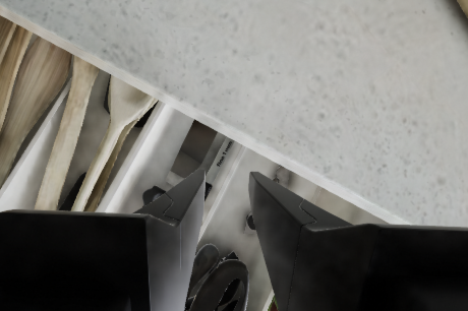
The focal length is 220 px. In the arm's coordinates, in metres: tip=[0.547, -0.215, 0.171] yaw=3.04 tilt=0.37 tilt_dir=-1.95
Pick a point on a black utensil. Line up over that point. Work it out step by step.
Black utensil: at (202, 301)
Where the gripper would land: (204, 160)
Error right in the image ≈ 0.001 m
Error up in the image ≈ -0.134 m
Image right, in the arm's axes = (cos(yaw), sin(yaw)) = (cos(3.04), sin(3.04)) = (-0.995, 0.101)
Image up, in the arm's axes = (-sin(yaw), cos(yaw)) = (-0.101, -0.995)
Move = error right × image right + error up × image up = 0.001 × (-0.995, 0.101) + (-0.134) × (-0.101, -0.995) = (0.013, 0.133) m
New position = tip + move = (0.547, -0.215) + (0.013, 0.133) = (0.560, -0.082) m
Distance to move = √(0.013² + 0.133²) = 0.134 m
Lined up before the move (within 0.02 m)? 0.134 ≥ 0.02, so no
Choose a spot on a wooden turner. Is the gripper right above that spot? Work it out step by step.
Wooden turner: at (0, 35)
Where the gripper would land: (204, 160)
Error right in the image ≈ -0.206 m
Error up in the image ≈ 0.118 m
Image right, in the arm's axes = (cos(yaw), sin(yaw)) = (cos(3.04), sin(3.04)) = (-0.995, 0.101)
Image up, in the arm's axes = (-sin(yaw), cos(yaw)) = (-0.101, -0.995)
Move = error right × image right + error up × image up = -0.206 × (-0.995, 0.101) + 0.118 × (-0.101, -0.995) = (0.193, -0.138) m
New position = tip + move = (0.547, -0.215) + (0.193, -0.138) = (0.740, -0.353) m
Distance to move = √(0.193² + (-0.138)²) = 0.237 m
Lined up (within 0.02 m)? 0.237 ≥ 0.02, so no
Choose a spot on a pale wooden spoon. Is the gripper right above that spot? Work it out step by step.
Pale wooden spoon: at (120, 94)
Where the gripper would land: (204, 160)
Error right in the image ≈ -0.087 m
Error up in the image ≈ 0.065 m
Image right, in the arm's axes = (cos(yaw), sin(yaw)) = (cos(3.04), sin(3.04)) = (-0.995, 0.101)
Image up, in the arm's axes = (-sin(yaw), cos(yaw)) = (-0.101, -0.995)
Move = error right × image right + error up × image up = -0.087 × (-0.995, 0.101) + 0.065 × (-0.101, -0.995) = (0.080, -0.073) m
New position = tip + move = (0.547, -0.215) + (0.080, -0.073) = (0.627, -0.288) m
Distance to move = √(0.080² + (-0.073)²) = 0.108 m
Lined up (within 0.02 m)? 0.108 ≥ 0.02, so no
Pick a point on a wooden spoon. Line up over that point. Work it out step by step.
Wooden spoon: at (22, 37)
Where the gripper would land: (204, 160)
Error right in the image ≈ -0.185 m
Error up in the image ≈ 0.117 m
Image right, in the arm's axes = (cos(yaw), sin(yaw)) = (cos(3.04), sin(3.04)) = (-0.995, 0.101)
Image up, in the arm's axes = (-sin(yaw), cos(yaw)) = (-0.101, -0.995)
Move = error right × image right + error up × image up = -0.185 × (-0.995, 0.101) + 0.117 × (-0.101, -0.995) = (0.172, -0.135) m
New position = tip + move = (0.547, -0.215) + (0.172, -0.135) = (0.719, -0.350) m
Distance to move = √(0.172² + (-0.135)²) = 0.219 m
Lined up before the move (within 0.02 m)? 0.219 ≥ 0.02, so no
